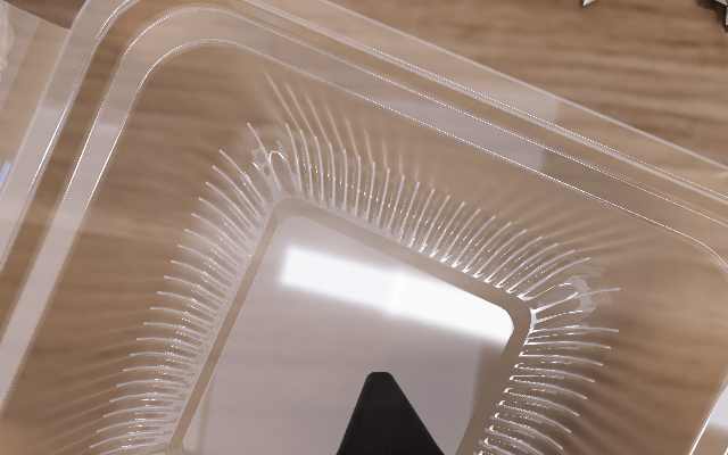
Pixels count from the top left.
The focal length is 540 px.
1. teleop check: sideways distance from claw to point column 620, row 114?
Around 0.057 m right.
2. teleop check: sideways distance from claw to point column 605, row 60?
Around 0.053 m right.
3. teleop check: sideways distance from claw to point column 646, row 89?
Around 0.063 m right.
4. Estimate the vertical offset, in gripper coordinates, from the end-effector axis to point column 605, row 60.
It's 0.061 m up.
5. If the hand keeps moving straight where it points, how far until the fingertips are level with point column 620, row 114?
It's 0.037 m.
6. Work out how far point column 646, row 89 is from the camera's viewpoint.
Maybe 0.124 m.
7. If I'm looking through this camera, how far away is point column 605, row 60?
0.124 m from the camera.
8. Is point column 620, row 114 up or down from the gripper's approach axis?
Go up.
